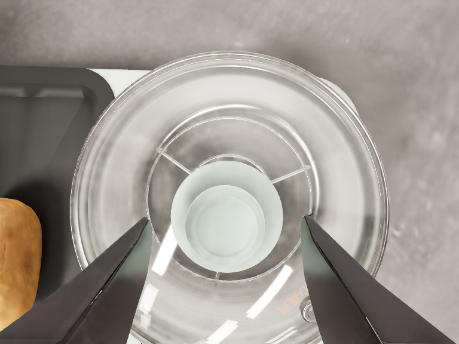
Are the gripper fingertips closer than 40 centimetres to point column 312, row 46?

yes

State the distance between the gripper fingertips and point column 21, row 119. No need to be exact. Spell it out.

twenty-two centimetres

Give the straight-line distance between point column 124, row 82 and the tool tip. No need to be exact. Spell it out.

seventeen centimetres

